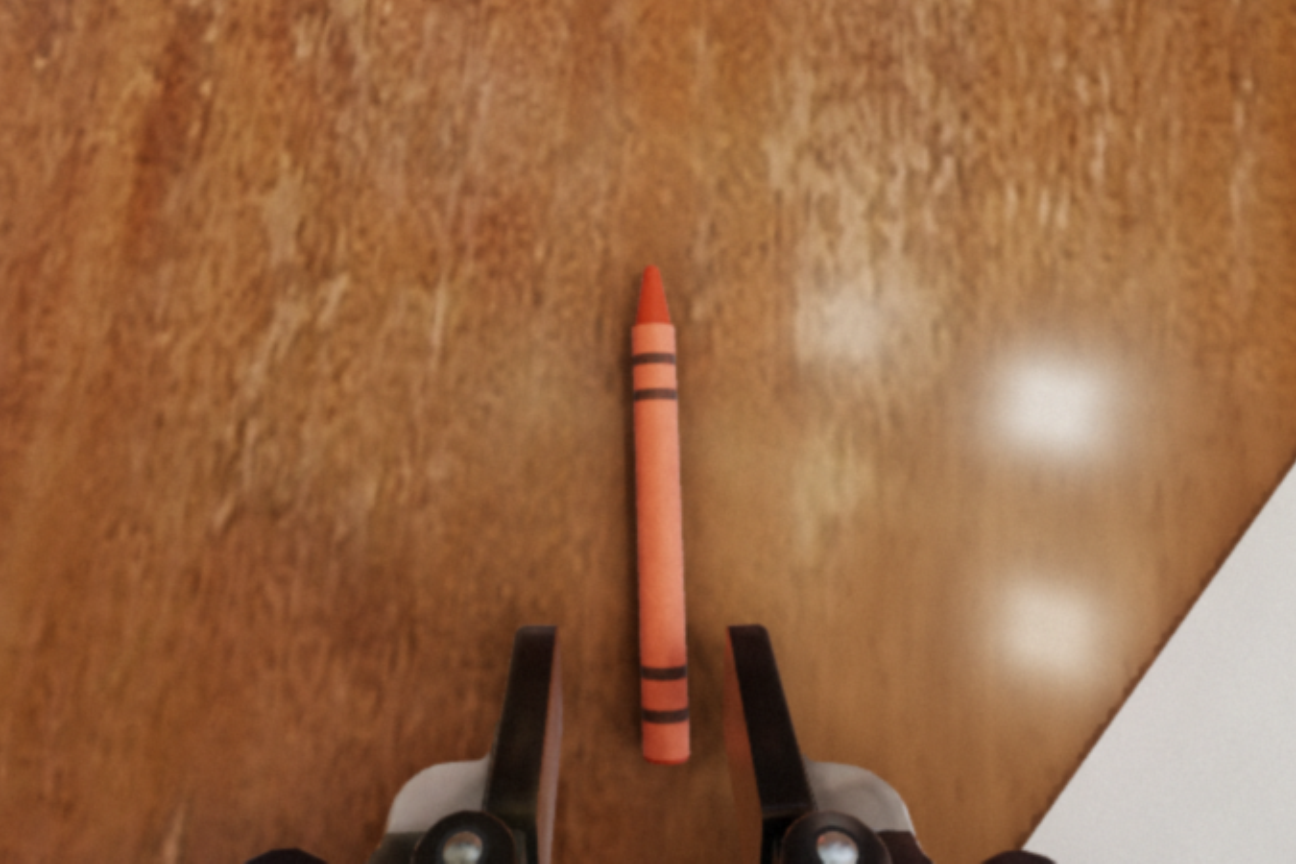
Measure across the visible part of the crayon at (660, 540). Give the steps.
Real size: about 8.6 cm
Endpoints: (653, 265), (666, 763)
Apparent size = sqrt((666 - 653)^2 + (763 - 265)^2) = 498 px
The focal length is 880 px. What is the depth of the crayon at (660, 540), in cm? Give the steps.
Depth = focal length * real size / apparent size = 880 * 8.6 / 498 = 15.2 cm
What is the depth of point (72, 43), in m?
0.185
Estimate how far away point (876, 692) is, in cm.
15.6
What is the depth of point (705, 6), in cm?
18.5
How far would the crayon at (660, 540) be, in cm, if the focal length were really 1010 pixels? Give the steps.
Depth = focal length * real size / apparent size = 1010 * 8.6 / 498 = 17.4 cm
